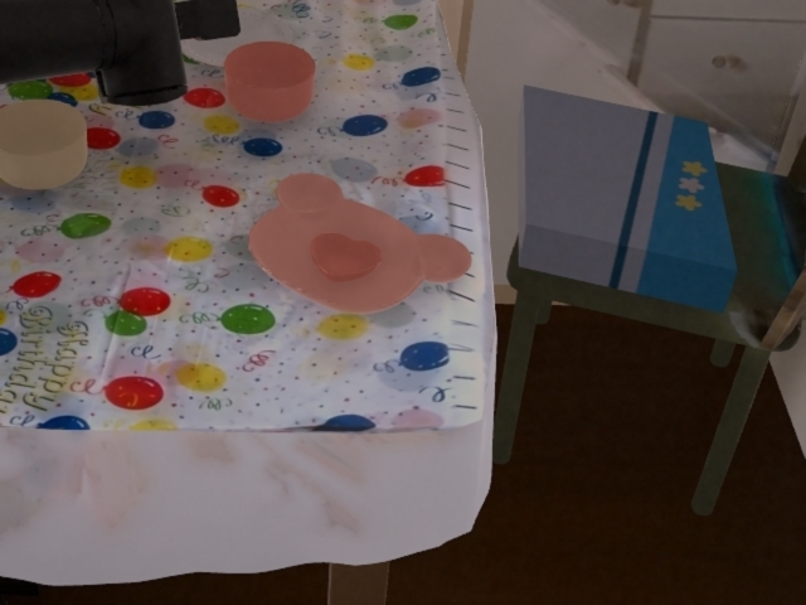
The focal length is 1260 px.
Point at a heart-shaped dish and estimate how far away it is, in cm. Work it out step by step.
Position in the image: (343, 265)
Edges: (310, 249), (375, 269)
Size in the image = sqrt((375 - 310)**2 + (269 - 249)**2) = 68 px
Physical size ~ 7.4 cm
Depth = focal length * physical size / size in the image = 1260 * 7.4 / 68 = 137.1 cm
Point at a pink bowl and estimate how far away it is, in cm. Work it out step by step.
Position in the image: (289, 78)
Edges: (225, 81), (314, 81)
Size in the image = 314 - 225 = 89 px
Physical size ~ 10.4 cm
Depth = focal length * physical size / size in the image = 1260 * 10.4 / 89 = 147.2 cm
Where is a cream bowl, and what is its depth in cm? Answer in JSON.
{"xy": [39, 156], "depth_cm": 132.4}
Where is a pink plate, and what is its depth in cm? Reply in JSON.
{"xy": [277, 251], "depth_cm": 130.9}
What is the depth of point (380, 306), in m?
1.22
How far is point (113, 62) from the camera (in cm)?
114.0
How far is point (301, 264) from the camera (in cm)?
130.2
